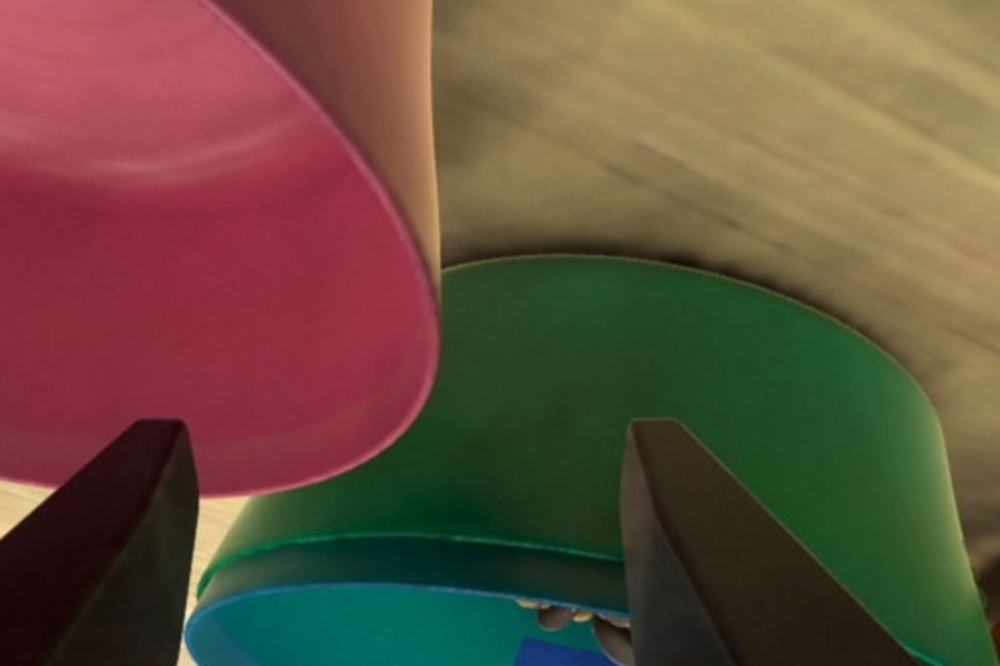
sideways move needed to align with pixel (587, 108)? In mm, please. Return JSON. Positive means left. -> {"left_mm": -20}
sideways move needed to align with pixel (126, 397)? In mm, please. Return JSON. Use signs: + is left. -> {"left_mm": 38}
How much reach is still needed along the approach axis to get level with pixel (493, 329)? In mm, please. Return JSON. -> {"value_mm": 55}
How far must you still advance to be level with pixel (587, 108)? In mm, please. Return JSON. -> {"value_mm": 59}
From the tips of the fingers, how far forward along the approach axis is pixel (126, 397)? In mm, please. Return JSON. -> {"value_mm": 45}
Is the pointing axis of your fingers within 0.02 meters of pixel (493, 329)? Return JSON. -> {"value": false}
